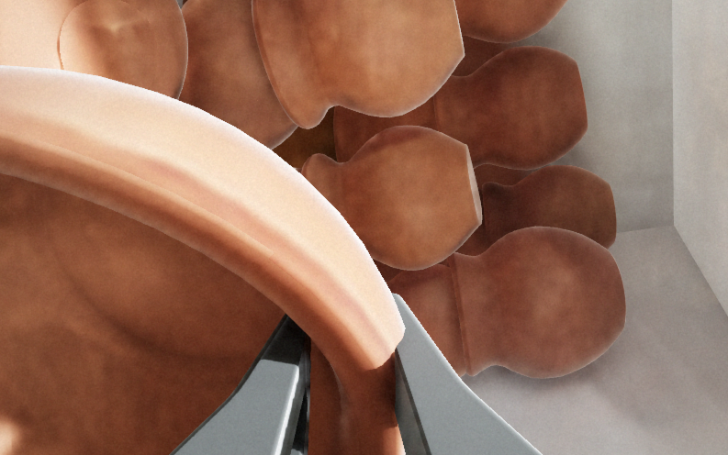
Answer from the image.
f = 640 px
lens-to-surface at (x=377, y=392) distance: 87 mm
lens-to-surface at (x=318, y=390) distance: 121 mm
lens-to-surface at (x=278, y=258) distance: 76 mm
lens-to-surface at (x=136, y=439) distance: 142 mm
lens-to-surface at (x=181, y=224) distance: 75 mm
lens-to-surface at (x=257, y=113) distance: 317 mm
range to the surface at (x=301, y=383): 94 mm
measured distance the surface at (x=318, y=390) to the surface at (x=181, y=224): 57 mm
